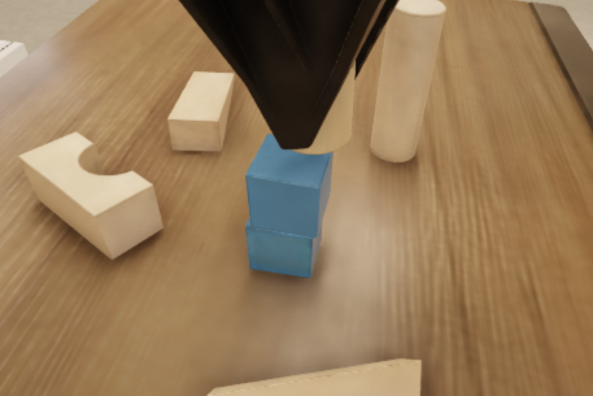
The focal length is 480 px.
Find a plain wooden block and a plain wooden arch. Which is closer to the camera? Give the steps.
Plain wooden block: pixel (201, 129), depth: about 27.9 cm
Plain wooden arch: pixel (117, 201), depth: about 21.1 cm
Depths: 21.1 < 27.9
Closer: plain wooden arch
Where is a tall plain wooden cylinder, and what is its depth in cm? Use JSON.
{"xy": [419, 24], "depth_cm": 23.9}
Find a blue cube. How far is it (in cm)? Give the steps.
Pixel: (275, 252)
Opposite edges: (246, 246), (317, 251)
Apparent size = sqrt((317 - 246)^2 + (251 - 246)^2) = 71 px
Real size: about 3.2 cm
Distance = focal length * real size / apparent size = 480 * 3.2 / 71 = 21.6 cm
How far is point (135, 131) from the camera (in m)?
0.29
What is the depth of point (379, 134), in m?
0.29
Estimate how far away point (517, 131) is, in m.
0.34
